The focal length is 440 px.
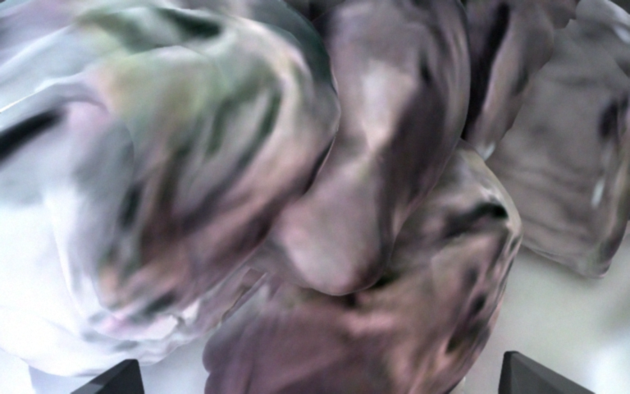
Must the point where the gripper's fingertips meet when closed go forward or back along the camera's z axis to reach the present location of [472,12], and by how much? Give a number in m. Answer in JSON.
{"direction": "forward", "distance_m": 0.021}

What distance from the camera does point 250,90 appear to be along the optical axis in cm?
8.2

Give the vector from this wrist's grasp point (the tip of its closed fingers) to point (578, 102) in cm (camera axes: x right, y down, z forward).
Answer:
(7.6, -7.2, 2.1)

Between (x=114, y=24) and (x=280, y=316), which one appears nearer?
(x=114, y=24)

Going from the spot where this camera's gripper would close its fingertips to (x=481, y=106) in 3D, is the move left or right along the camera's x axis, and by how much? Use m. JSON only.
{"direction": "right", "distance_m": 0.047}

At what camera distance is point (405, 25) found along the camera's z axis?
0.344 feet

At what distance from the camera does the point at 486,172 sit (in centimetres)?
11.7

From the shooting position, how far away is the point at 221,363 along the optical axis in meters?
0.110

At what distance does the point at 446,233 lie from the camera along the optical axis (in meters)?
0.106

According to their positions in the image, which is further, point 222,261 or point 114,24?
point 222,261

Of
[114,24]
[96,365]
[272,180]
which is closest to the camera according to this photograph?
[114,24]

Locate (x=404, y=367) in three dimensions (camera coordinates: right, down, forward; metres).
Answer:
(0.020, 0.038, 0.100)

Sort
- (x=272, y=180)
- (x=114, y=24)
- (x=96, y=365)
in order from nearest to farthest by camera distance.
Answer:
(x=114, y=24) < (x=272, y=180) < (x=96, y=365)

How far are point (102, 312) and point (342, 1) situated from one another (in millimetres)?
90

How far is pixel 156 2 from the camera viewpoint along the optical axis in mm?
78

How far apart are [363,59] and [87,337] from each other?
0.308ft

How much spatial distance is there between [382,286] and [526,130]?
7.3cm

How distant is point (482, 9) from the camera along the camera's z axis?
0.439 feet

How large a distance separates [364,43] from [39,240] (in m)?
0.080

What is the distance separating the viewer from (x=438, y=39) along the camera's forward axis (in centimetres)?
10.5

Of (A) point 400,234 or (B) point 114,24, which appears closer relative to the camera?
(B) point 114,24

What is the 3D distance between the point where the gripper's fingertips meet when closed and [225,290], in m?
0.032

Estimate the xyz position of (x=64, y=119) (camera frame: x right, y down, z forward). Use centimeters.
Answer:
(-3.9, -1.2, 6.9)

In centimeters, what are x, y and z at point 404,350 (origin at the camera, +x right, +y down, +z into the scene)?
(2.0, 3.4, 9.9)

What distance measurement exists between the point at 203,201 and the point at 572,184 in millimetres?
108

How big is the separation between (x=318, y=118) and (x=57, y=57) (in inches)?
1.85

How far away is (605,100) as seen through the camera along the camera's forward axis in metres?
0.130
